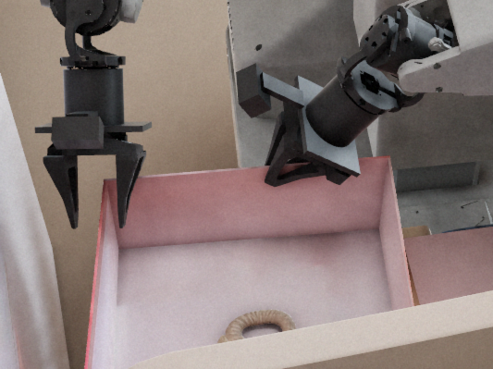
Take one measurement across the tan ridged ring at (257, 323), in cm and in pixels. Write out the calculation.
True span ≈ 6.8 cm
Edge pixels: (225, 329), (291, 317)
Apparent span = √((291 - 225)² + (329 - 317)²) = 67 px
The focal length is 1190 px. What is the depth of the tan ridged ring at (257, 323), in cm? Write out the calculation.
Distance from the camera = focal length · true span / apparent span = 1190 · 6.8 / 67 = 120.8 cm
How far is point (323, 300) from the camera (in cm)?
124.4
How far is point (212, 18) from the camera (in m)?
2.149
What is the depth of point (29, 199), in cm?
157.6
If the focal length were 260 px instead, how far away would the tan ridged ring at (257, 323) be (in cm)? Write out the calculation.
Distance from the camera = focal length · true span / apparent span = 260 · 6.8 / 67 = 26.4 cm
